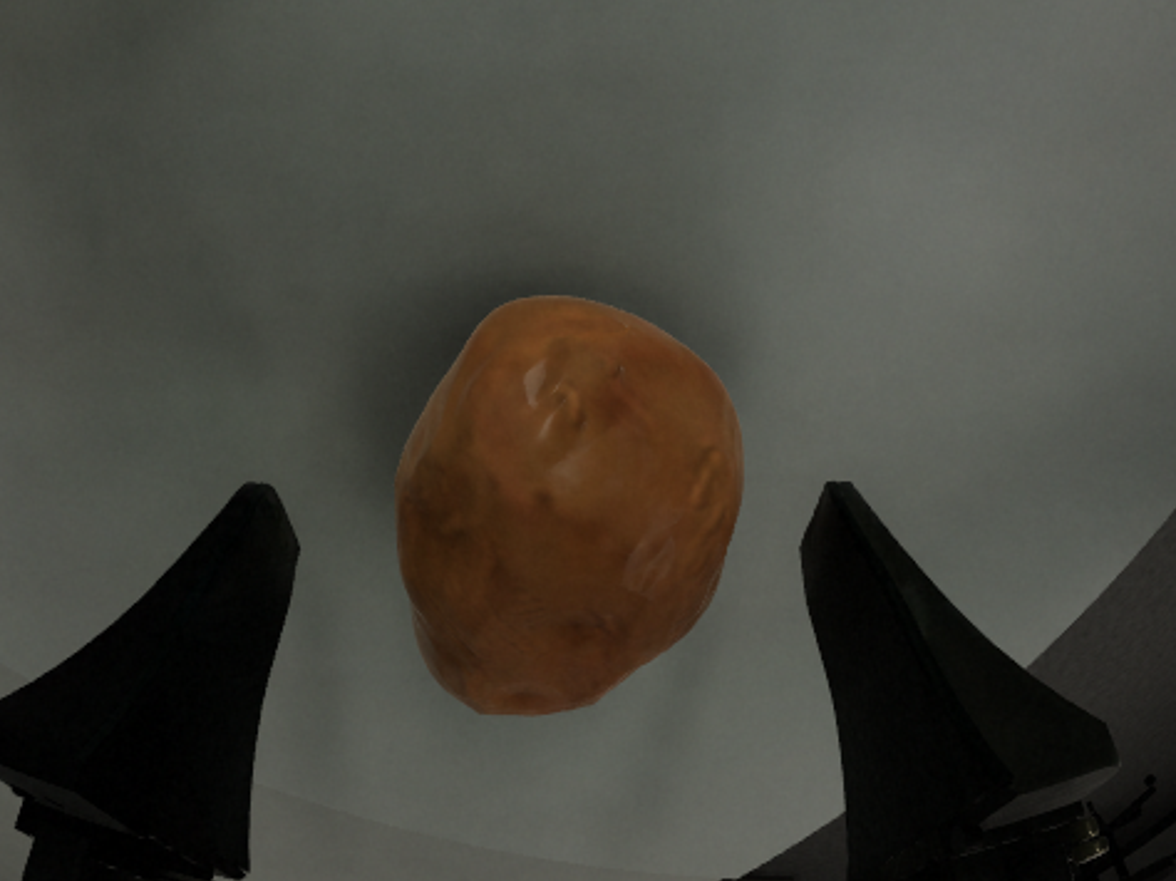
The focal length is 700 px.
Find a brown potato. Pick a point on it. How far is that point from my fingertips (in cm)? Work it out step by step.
Where the fingertips would meet: pixel (549, 521), depth ≈ 12.8 cm
Brown potato: pixel (579, 534), depth ≈ 9.8 cm
Forward = object depth - fingertip depth = 9.8 - 12.8 = -3.0 cm
Right of the fingertips ≈ 0.6 cm
Down from the fingertips ≈ -0.5 cm
Total distance = √(forward² + right² + down²) = √((-3.0)² + 0.6² + (-0.5)²) = 3.1 cm
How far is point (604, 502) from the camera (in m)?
0.099
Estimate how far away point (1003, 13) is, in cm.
11.1
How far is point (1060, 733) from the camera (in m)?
0.064
